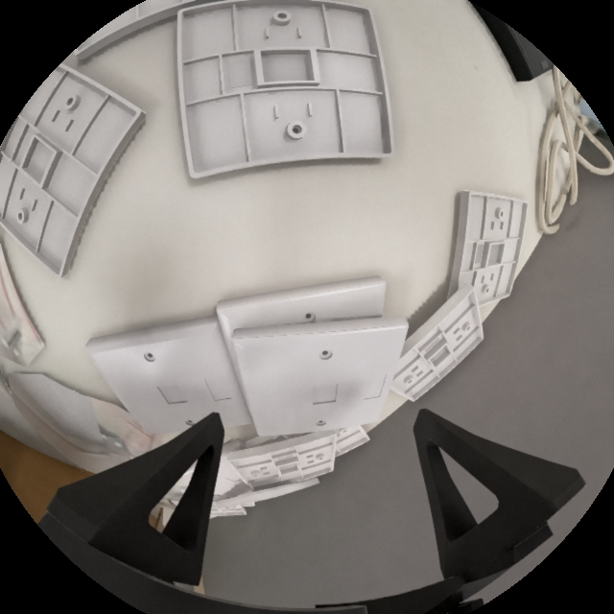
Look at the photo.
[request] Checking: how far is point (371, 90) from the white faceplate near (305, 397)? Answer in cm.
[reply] 16.4
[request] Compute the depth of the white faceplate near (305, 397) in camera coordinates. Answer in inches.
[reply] 5.1
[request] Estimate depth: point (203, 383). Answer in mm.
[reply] 124
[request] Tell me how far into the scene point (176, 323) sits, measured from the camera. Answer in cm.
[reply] 11.0
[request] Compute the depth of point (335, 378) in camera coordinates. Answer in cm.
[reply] 12.4
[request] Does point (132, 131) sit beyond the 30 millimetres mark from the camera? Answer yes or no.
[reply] Yes
